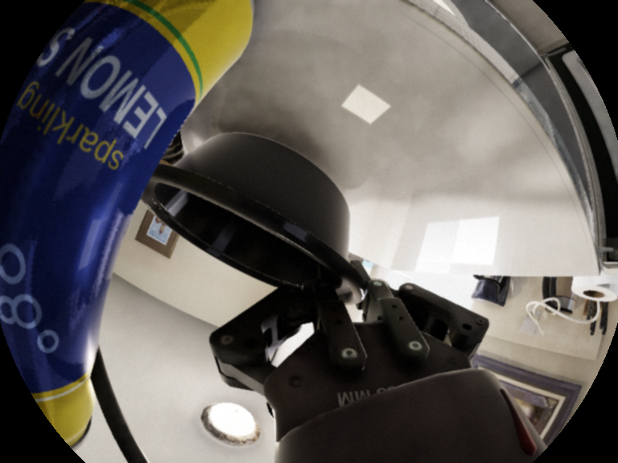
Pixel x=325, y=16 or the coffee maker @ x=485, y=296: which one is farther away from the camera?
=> Farther: the coffee maker @ x=485, y=296
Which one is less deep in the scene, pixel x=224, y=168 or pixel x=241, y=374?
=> Pixel x=241, y=374 is in front.
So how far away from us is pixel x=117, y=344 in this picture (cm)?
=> Approximately 88.7 cm.
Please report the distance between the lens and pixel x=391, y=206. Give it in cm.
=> Close to 14.6 cm.
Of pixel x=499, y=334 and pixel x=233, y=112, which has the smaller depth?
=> Pixel x=233, y=112 is closer to the camera.
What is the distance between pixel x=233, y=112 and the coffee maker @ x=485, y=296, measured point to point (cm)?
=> It's about 97.2 cm.
